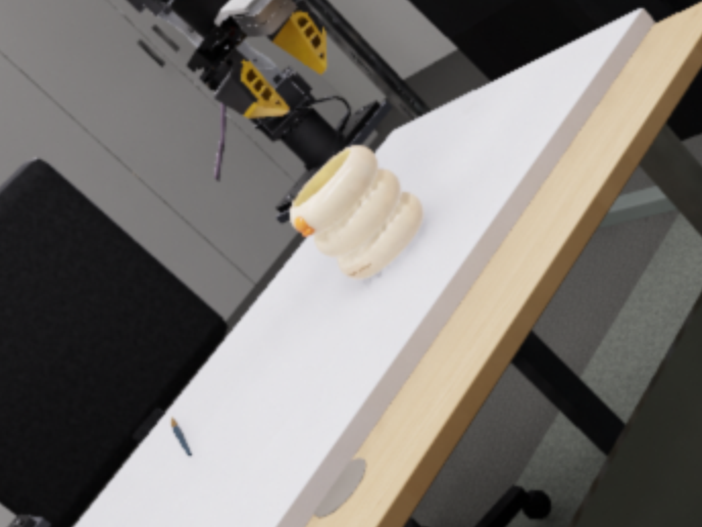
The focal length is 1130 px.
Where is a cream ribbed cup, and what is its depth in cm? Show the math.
Location: (360, 209)
Opposite edges: (320, 251), (395, 175)
Span in pixels = sqrt((395 - 320)^2 + (251 - 175)^2) = 107 px
Physical span ≈ 10.2 cm
Depth = focal length * physical span / span in pixels = 1130 * 10.2 / 107 = 107.7 cm
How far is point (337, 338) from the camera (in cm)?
102.4
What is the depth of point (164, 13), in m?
1.303
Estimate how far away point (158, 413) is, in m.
1.787
